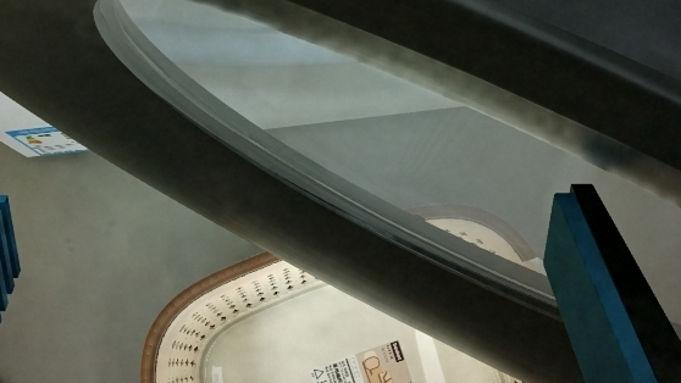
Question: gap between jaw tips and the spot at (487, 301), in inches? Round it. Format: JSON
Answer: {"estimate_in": 14}

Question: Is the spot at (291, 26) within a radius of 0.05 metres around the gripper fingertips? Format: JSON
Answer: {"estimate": true}

